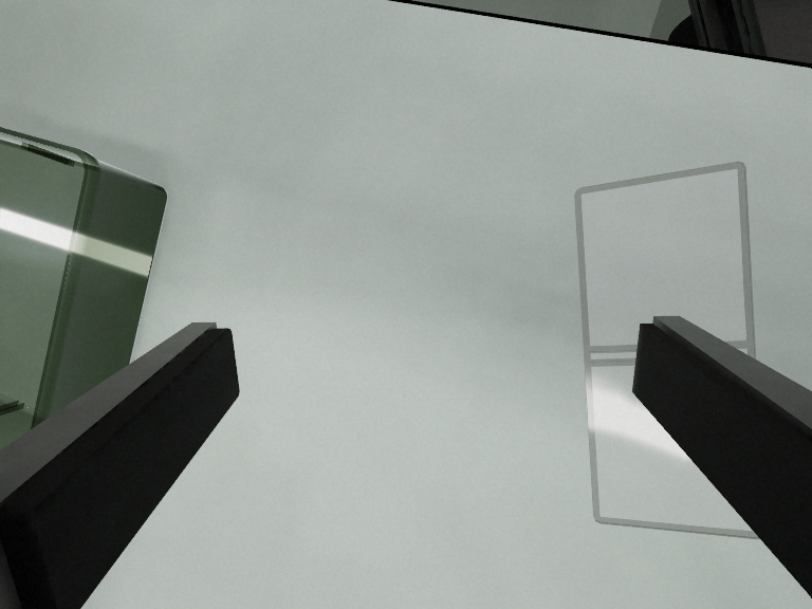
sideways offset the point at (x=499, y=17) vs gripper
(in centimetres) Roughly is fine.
right: 2 cm

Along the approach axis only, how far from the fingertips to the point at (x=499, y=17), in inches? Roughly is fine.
4 in

